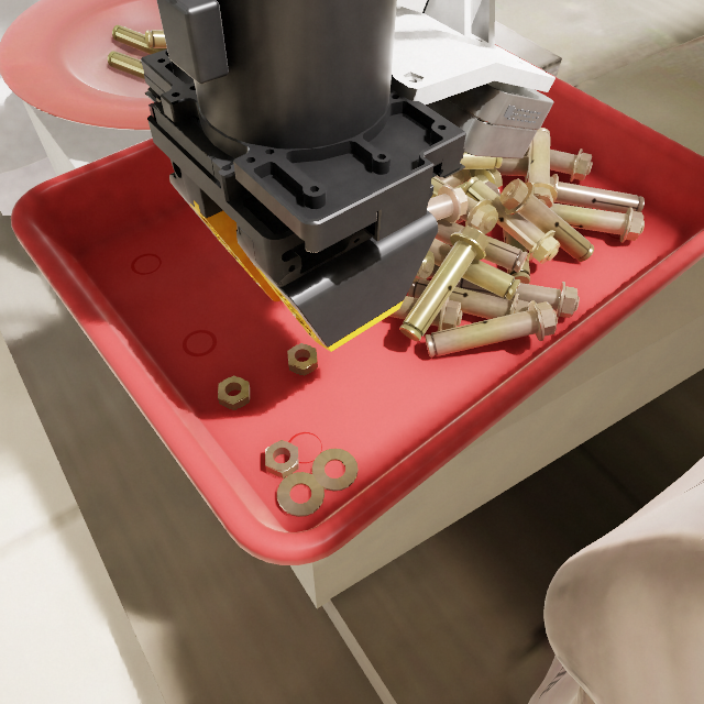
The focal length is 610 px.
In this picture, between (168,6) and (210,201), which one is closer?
(168,6)

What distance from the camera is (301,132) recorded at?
0.163m

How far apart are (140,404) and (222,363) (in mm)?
59

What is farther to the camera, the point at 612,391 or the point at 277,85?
the point at 612,391

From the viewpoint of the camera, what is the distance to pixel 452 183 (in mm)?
353

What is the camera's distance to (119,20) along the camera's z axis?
0.457 metres

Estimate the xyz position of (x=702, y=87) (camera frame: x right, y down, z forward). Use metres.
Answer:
(0.257, -0.194, 0.450)

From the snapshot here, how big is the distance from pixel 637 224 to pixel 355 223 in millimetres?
231

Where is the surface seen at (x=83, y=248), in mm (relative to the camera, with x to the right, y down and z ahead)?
(-144, -56, 329)

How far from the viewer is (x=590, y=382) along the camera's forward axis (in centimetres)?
29.7

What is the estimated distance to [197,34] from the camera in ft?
0.460

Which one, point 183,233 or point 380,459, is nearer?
point 380,459

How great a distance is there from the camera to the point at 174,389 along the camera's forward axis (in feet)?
0.886

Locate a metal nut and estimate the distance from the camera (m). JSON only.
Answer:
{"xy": [310, 367], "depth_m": 0.282}

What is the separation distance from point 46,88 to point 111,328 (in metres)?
0.214

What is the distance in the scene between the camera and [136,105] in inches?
14.71

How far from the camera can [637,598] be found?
0.115 m

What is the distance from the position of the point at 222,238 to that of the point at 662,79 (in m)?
0.395

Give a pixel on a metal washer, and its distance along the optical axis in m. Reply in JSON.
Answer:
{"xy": [322, 458], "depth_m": 0.257}
